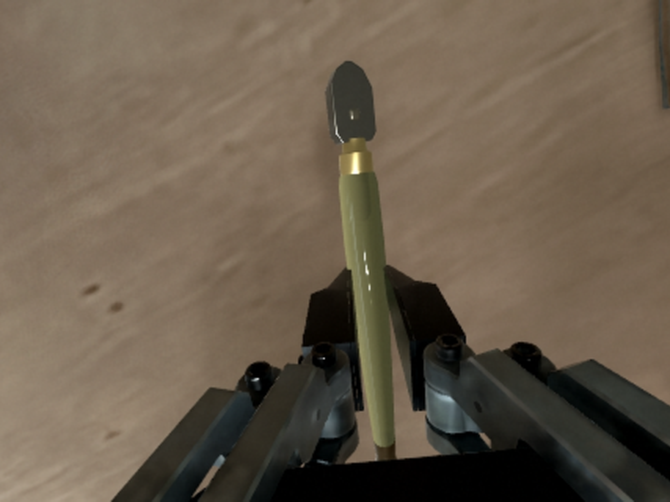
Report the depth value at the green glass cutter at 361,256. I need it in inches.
About 4.9 in.
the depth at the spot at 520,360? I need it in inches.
The camera is 2.4 in from the spot at 520,360.
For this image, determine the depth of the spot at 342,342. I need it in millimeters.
I'd say 79 mm.
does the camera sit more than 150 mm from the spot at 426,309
no
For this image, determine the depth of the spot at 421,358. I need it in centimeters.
Close to 7.8 cm.
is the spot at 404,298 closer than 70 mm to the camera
no
